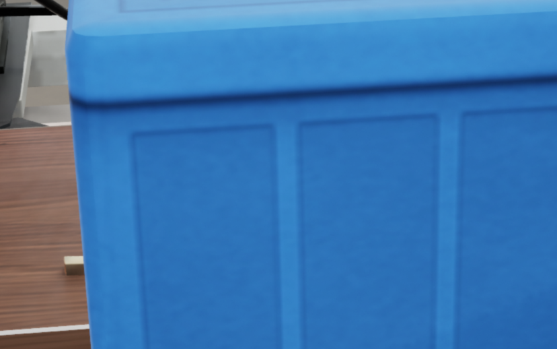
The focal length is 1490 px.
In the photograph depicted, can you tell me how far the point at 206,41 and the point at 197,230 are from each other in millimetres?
35

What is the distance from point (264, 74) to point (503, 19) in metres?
0.043

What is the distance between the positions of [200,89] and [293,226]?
31 millimetres

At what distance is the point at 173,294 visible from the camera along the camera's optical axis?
271 mm

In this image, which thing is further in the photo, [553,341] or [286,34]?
[553,341]

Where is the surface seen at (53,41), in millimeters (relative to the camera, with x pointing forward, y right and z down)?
(1014, -153, -90)

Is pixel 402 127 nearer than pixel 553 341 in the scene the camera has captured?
Yes

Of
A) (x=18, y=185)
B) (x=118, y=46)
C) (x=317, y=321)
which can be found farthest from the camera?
(x=18, y=185)

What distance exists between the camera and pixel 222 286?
272 mm

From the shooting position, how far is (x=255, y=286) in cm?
27.3

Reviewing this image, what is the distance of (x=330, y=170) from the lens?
0.265 metres

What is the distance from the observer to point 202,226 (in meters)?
0.267

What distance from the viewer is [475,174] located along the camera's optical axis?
0.881 ft

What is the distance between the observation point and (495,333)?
0.925 feet

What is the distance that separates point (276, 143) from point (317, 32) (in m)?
0.021

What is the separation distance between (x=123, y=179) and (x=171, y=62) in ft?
0.076

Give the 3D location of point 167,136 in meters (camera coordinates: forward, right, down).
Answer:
(0.259, -0.019, -0.007)

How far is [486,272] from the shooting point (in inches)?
10.89

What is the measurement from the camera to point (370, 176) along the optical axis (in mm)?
266

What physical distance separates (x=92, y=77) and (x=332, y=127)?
0.043 meters

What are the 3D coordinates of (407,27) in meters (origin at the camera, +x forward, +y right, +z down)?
(0.257, 0.022, -0.025)

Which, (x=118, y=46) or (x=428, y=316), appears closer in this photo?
(x=118, y=46)

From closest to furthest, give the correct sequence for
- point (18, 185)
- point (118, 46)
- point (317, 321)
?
point (118, 46), point (317, 321), point (18, 185)
